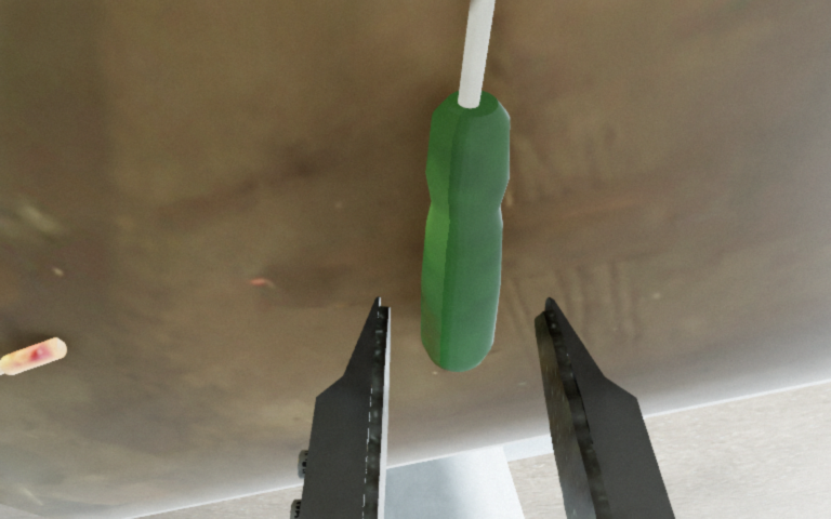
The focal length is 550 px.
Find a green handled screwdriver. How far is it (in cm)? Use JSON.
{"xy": [463, 310], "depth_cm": 15.9}
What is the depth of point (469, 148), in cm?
12.2
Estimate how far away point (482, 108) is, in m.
0.12
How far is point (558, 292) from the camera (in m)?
0.19
